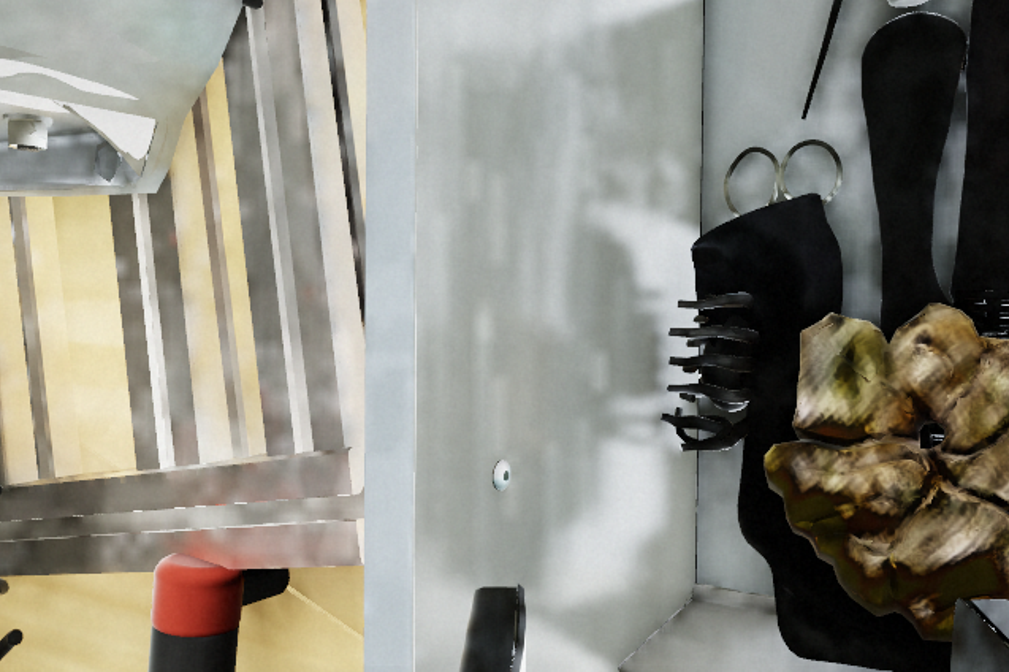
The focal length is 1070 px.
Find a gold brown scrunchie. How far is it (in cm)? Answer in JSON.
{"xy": [838, 469], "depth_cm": 34.9}
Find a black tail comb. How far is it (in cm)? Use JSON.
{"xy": [835, 11], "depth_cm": 40.6}
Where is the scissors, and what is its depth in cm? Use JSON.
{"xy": [776, 165], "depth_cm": 42.1}
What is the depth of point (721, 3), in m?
0.437
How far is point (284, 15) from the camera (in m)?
0.376
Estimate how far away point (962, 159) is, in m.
0.386
